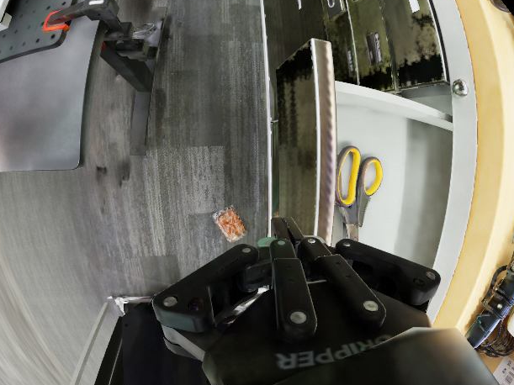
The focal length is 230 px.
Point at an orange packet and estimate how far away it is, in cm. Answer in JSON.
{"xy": [227, 217], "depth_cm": 107.4}
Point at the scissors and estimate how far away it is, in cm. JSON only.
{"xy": [348, 207], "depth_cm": 25.8}
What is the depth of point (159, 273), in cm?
110.9
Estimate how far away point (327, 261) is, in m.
0.092
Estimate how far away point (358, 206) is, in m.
0.256
